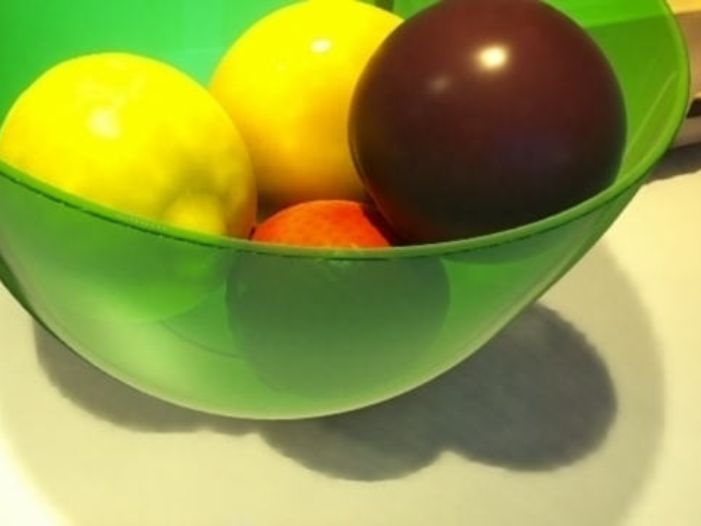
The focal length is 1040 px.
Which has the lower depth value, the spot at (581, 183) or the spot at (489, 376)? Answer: the spot at (581, 183)
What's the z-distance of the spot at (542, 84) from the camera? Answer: ~17.8 centimetres
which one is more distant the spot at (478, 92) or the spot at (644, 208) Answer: the spot at (644, 208)
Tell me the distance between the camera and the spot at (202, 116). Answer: ~19.8 centimetres
